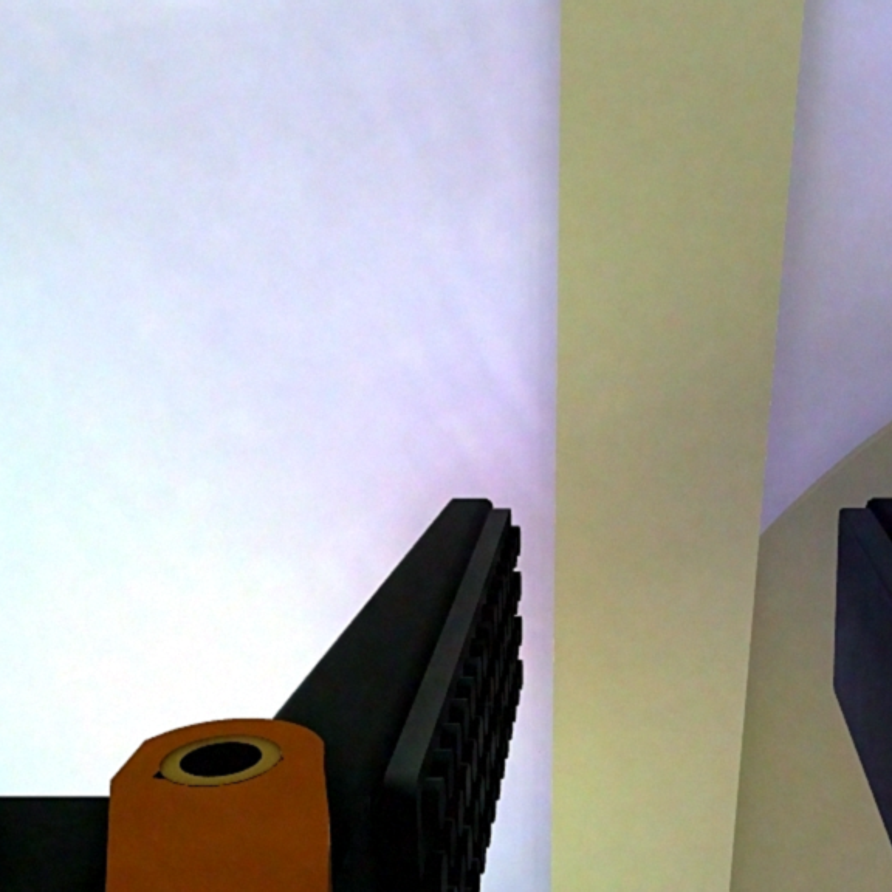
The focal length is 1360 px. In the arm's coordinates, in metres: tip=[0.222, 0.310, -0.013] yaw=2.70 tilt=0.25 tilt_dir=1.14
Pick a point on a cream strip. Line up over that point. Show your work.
Cream strip: pixel (705, 336)
Going straight down, the gripper lands at: (673, 496)
Gap right in the picture: about 0.004 m
Gap up in the picture: about 0.020 m
Picture right, in the arm's axes = (cos(yaw), sin(yaw)) = (cos(2.70), sin(2.70)) = (-0.904, 0.427)
Picture up, in the arm's axes = (-sin(yaw), cos(yaw)) = (-0.427, -0.904)
Move = gap right * picture right + gap up * picture up = 0.004 * (-0.904, 0.427) + 0.020 * (-0.427, -0.904) = (-0.012, -0.016) m
Goal = tip + move = (0.222, 0.310) + (-0.012, -0.016) = (0.210, 0.294) m
Length of the move = sqrt((-0.012)^2 + (-0.016)^2) = 0.02000 m
Lined up to begin with (within 0.02 m)? 0.02000 >= 0.02, so no
